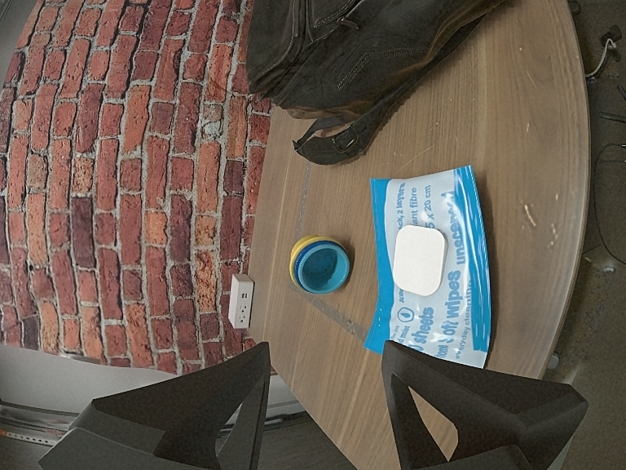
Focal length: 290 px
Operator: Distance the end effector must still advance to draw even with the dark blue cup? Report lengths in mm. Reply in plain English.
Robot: 277 millimeters from the fingertips.
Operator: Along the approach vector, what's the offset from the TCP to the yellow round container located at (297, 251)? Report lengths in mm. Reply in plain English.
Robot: Around 280 millimeters to go.
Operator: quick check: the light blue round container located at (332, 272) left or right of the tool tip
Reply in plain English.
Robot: Should be right.
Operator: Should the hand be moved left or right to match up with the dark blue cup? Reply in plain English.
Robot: I'm going with left.
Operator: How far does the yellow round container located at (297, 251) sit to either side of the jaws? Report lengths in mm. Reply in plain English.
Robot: Probably 27 millimeters left.
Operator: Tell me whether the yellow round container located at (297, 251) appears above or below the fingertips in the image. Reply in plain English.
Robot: The yellow round container located at (297, 251) appears above the fingertips in the image.
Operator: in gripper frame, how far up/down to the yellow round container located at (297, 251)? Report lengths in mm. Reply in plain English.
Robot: You'd move 32 millimeters down.
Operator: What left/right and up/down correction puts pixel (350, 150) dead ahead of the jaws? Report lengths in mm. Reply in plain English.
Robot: It needs 49 millimeters right and 107 millimeters up.
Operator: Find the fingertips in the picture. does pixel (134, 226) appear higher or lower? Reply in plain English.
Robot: In the picture, pixel (134, 226) appears higher than the fingertips.
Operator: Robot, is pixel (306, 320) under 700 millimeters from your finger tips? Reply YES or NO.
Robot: YES
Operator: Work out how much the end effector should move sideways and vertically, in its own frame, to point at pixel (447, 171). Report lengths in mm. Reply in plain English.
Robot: Move the gripper 119 millimeters right and 77 millimeters up.
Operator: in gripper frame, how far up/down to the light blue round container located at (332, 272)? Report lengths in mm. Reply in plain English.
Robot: It's 73 millimeters down in the gripper's frame.
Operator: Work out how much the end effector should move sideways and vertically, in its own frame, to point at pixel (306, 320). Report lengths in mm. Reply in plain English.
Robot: The sideways and vertical offset from the gripper's axis to pixel (306, 320) is 17 millimeters left and 185 millimeters down.
